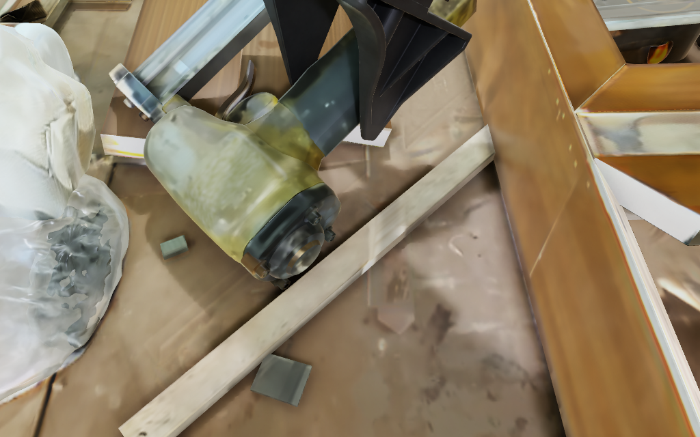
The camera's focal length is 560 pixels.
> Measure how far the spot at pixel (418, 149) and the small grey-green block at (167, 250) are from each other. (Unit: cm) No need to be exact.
That's roughly 19 centimetres.
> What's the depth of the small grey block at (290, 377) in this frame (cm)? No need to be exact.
That's 30 centimetres.
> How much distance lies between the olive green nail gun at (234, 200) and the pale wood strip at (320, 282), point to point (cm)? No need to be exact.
It's about 7 centimetres.
